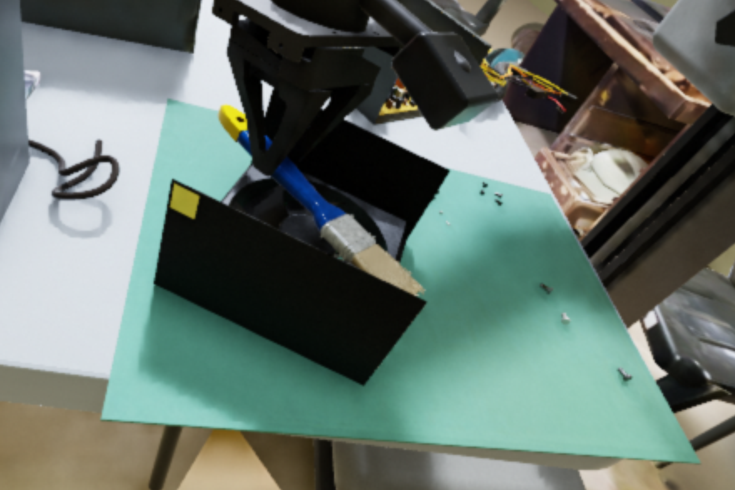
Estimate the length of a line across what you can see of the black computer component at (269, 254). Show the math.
Actual size ≈ 13.9 cm
Opposite edges: (167, 205), (410, 323)
Apparent size = sqrt((410 - 167)^2 + (323 - 205)^2) = 270 px
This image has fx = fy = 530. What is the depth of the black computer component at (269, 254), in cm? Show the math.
Depth = focal length * actual size / apparent size = 530 * 13.9 / 270 = 27.3 cm
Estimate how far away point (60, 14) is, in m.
0.47
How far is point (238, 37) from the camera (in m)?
0.30
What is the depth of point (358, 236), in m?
0.33
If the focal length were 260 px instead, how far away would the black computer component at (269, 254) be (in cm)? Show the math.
Depth = focal length * actual size / apparent size = 260 * 13.9 / 270 = 13.4 cm
